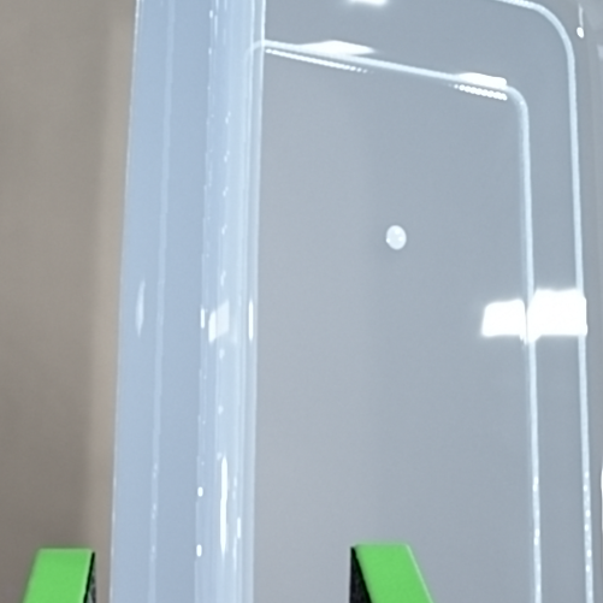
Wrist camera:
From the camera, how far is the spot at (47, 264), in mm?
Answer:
245 millimeters
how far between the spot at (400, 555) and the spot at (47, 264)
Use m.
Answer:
0.122 meters
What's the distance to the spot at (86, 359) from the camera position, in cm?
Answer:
24.9 centimeters
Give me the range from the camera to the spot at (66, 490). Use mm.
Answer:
245 millimeters
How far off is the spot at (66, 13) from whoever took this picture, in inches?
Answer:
9.9 inches
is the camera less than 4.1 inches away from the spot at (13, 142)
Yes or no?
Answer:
no
